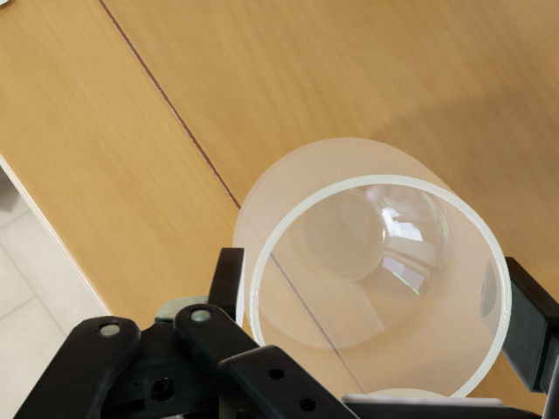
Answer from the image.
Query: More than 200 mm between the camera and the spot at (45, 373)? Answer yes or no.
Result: no
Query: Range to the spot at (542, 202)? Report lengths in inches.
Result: That's 10.0 in.
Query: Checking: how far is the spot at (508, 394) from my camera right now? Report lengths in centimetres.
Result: I'd say 26.2 cm.
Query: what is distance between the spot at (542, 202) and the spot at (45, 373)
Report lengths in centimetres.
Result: Estimated: 23.5 cm.
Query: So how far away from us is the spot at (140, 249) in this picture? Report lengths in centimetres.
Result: I'd estimate 25.5 cm.
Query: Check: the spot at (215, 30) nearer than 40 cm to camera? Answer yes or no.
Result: yes
